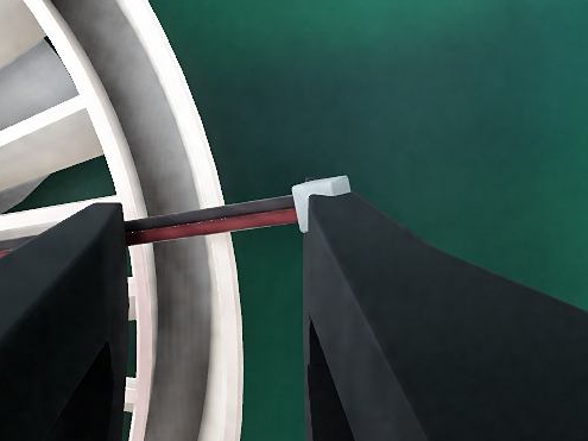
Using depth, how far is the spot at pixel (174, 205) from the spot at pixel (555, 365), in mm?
99
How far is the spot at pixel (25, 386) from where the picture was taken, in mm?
84
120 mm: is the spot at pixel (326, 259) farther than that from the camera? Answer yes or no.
No.
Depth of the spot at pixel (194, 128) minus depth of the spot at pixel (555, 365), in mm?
59
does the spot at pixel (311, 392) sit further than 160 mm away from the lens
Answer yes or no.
No.
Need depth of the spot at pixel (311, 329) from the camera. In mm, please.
116
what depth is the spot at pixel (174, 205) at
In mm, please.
160
